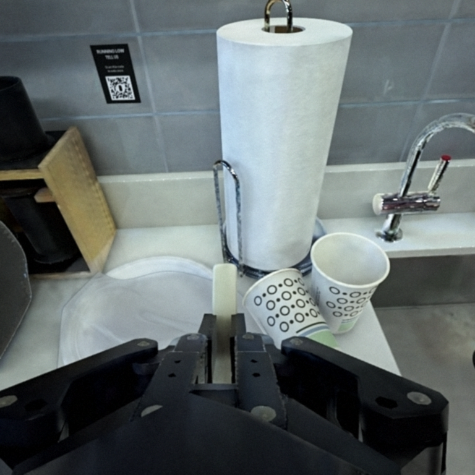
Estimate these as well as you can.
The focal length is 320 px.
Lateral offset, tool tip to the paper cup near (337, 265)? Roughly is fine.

The horizontal offset in the image from the tool tip to the paper cup near (337, 265) is 0.14 m right.

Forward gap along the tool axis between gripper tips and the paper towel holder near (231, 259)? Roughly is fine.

The along-axis distance from the fingertips to the paper towel holder near (231, 259) works out to 0.32 m.

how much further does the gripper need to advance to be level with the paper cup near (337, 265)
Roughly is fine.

The approach depth from the fingertips to the paper cup near (337, 265) is about 0.26 m.

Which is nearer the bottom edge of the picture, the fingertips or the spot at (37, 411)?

The spot at (37, 411) is closer to the bottom edge than the fingertips.

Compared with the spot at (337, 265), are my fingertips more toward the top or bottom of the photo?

The fingertips are closer to the bottom edge than the spot at (337, 265).

